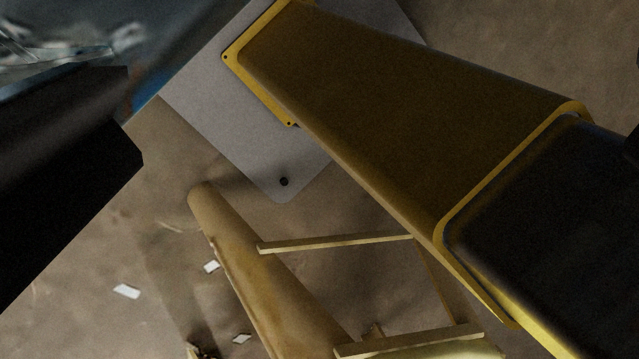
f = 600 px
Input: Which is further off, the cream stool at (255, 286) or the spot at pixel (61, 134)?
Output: I think the cream stool at (255, 286).
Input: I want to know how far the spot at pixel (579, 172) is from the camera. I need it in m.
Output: About 0.413 m from the camera.
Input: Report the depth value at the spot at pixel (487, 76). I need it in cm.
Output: That's 53.9 cm.
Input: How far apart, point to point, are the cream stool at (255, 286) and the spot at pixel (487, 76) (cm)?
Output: approx 53.0 cm
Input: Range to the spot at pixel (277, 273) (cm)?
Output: The depth is 92.6 cm.
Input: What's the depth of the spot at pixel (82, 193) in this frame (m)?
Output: Roughly 0.095 m from the viewpoint.
